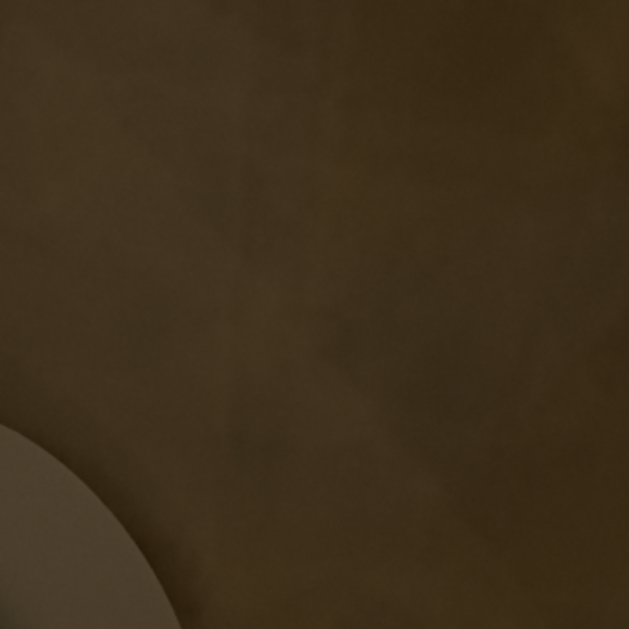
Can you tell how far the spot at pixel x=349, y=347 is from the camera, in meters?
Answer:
0.143 meters.
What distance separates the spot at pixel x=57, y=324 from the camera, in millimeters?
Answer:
156 millimeters.
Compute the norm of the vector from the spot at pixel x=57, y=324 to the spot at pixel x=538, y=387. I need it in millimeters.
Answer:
81 millimeters.
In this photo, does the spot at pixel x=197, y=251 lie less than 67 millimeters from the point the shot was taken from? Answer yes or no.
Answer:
No.
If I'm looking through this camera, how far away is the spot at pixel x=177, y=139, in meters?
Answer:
0.135 meters.
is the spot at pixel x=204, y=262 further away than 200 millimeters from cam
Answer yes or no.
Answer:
No.
